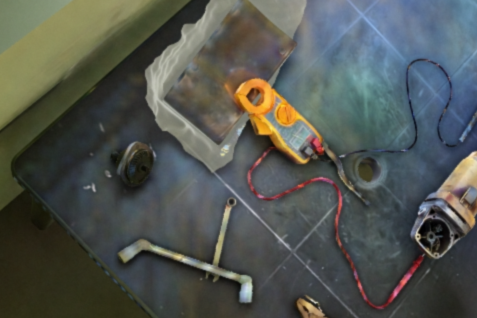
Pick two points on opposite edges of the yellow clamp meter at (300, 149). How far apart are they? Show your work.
Real size ≈ 6.0 cm
Edges: (290, 160), (317, 133)
Size in pixels = √((317 − 290)² + (160 − 133)²) = 38 px
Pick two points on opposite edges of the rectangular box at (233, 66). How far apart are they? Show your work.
Real size ≈ 19.7 cm
Edges: (190, 122), (269, 20)
Size in pixels = √((269 − 190)² + (122 − 20)²) = 129 px
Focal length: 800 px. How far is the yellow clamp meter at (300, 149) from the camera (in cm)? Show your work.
Distance = focal length × real size ÷ size in pixels = 800 × 6.0 ÷ 38 = 126.3 cm
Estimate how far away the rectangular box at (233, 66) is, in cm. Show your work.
Distance = focal length × real size ÷ size in pixels = 800 × 19.7 ÷ 129 = 122.2 cm
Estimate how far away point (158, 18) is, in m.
1.339
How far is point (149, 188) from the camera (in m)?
1.150
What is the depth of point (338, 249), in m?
1.228
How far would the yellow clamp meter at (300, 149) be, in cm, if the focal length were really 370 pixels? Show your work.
Distance = focal length × real size ÷ size in pixels = 370 × 6.0 ÷ 38 = 58.4 cm
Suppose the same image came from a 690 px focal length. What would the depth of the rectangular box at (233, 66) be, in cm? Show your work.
Distance = focal length × real size ÷ size in pixels = 690 × 19.7 ÷ 129 = 105.4 cm
